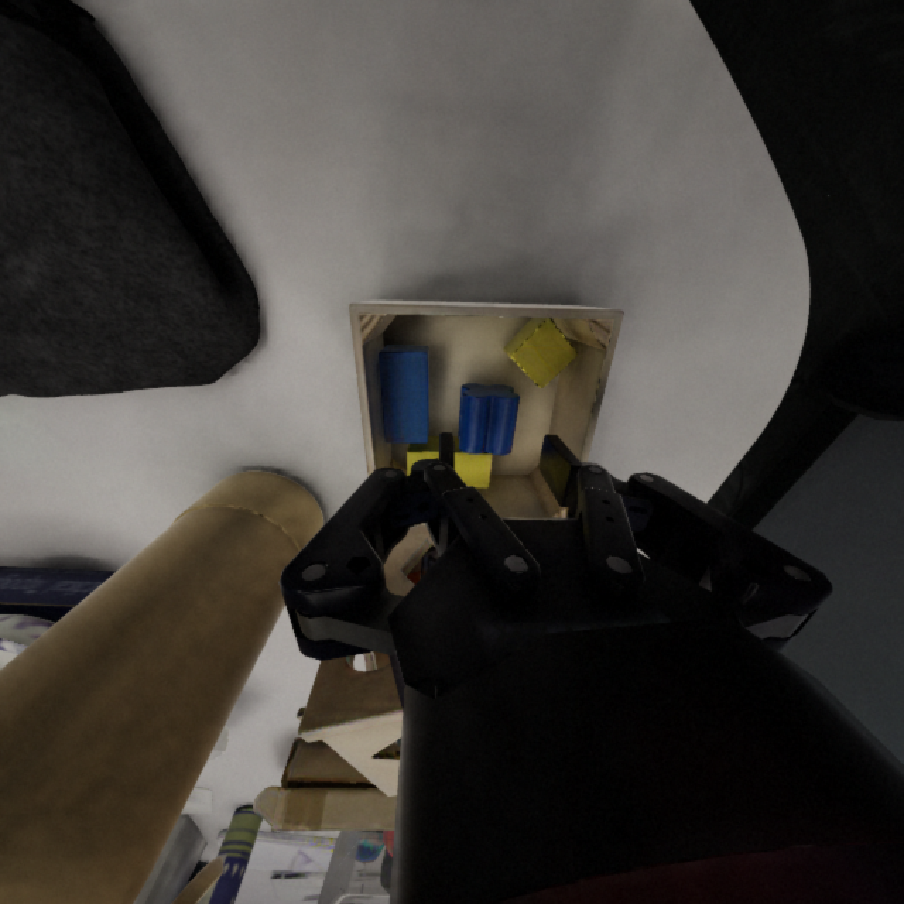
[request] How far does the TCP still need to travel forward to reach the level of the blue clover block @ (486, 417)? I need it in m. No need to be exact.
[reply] 0.03
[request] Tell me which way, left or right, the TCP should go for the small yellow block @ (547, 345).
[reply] right
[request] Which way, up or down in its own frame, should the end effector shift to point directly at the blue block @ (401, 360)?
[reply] up
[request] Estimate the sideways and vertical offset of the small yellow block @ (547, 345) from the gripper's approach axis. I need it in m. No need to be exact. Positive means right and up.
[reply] (0.03, 0.05)
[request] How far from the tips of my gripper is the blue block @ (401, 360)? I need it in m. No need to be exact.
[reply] 0.08
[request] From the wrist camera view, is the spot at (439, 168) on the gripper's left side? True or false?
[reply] true
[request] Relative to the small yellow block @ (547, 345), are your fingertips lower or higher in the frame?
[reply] lower
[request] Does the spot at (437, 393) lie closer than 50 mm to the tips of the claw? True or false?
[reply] false
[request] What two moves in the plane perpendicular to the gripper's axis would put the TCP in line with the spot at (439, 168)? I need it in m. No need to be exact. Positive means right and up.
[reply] (-0.03, 0.14)
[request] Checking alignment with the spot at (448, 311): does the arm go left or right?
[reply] left
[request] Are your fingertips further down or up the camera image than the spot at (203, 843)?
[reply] up
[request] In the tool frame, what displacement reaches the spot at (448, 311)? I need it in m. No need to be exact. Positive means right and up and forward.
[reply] (-0.03, 0.07, 0.01)
